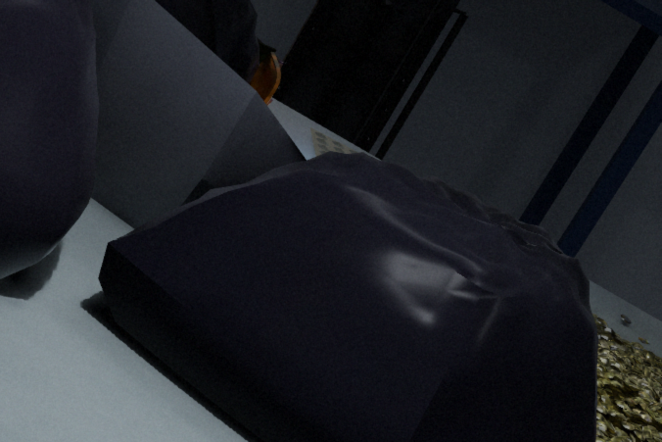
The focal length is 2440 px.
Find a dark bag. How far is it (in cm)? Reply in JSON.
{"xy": [458, 428], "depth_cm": 152.3}
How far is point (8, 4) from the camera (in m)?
1.49
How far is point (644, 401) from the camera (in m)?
2.03
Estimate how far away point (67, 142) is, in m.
1.51
